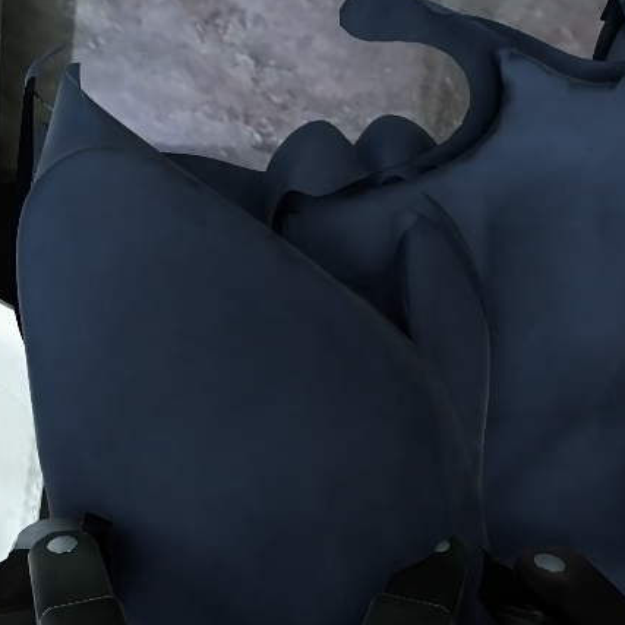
Q: distance between the spot at (98, 316) and the spot at (275, 529)?
A. 2.7 cm B. 4.8 cm

B

How far is the spot at (98, 316) from where the picture was taken?
A. 6.8 cm B. 14.5 cm

B

Looking at this photo, what's the depth of the spot at (275, 529)?
A. 14.2 cm B. 29.6 cm

A

